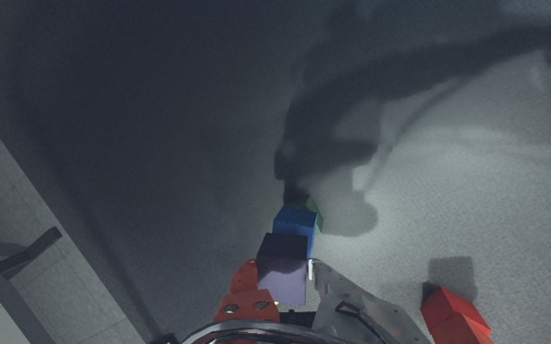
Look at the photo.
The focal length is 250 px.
The red cube at pixel column 434, row 312 is how far from the purple cube at pixel column 274, row 263?
0.16 m.
Measured from the camera, is the purple cube at pixel column 274, row 263 farther than the red cube at pixel column 434, row 312? Answer yes or no.
No.
What distance separates the surface at column 380, row 131 from the surface at column 374, row 80?
0.04 m.
How far is it from the surface at column 274, row 98 over to the surface at column 448, row 285?
0.22 m.
